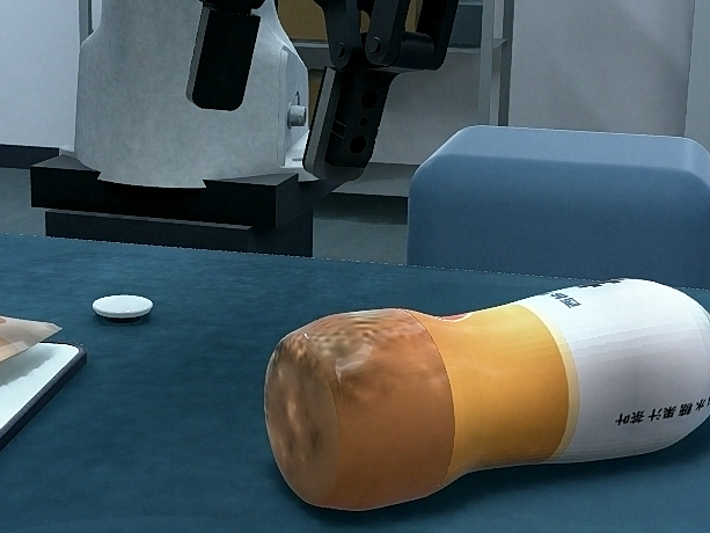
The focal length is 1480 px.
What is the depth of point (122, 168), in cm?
94.4
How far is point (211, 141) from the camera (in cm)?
93.8
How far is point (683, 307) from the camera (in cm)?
54.7
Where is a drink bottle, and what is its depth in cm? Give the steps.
Location: (606, 395)
Opposite edges: (496, 307), (518, 465)
Size in the image = √((518 - 496)² + (465 - 307)²) = 160 px
True size ≈ 5.7 cm
Distance = focal length · true size / size in the image = 1480 · 5.7 / 160 = 52.7 cm
